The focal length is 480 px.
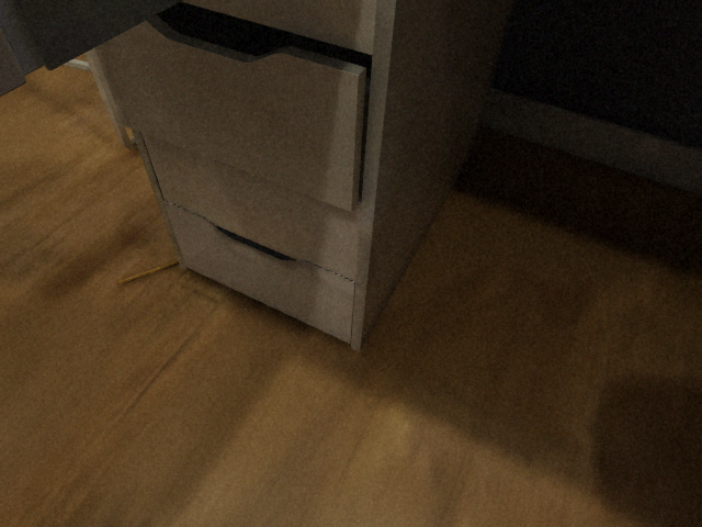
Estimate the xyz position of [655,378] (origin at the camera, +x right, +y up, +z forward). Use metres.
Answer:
(0.485, -0.183, 0.773)

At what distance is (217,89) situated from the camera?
494 millimetres

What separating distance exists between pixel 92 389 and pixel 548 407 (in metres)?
0.682

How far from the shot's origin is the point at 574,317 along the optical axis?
84.3cm

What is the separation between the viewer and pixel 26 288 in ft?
2.723

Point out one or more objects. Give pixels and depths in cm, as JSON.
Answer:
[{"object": "drawer", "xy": [321, 291], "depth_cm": 70.2}]

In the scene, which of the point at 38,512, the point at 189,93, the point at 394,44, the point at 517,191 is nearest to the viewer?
the point at 394,44

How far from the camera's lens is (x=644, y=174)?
110.5 cm

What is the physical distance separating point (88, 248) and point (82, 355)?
23.1 cm

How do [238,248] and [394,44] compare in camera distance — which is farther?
[238,248]

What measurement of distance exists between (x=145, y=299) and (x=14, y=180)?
1.489 ft

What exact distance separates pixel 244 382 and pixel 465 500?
1.160ft

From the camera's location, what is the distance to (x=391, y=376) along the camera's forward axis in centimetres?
75.4

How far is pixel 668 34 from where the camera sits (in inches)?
36.40

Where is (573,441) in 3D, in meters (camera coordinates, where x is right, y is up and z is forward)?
(0.320, -0.257, 0.699)

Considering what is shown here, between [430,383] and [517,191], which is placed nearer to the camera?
[430,383]

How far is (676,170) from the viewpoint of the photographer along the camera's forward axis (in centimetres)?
106.7

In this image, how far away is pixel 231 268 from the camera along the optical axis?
783mm
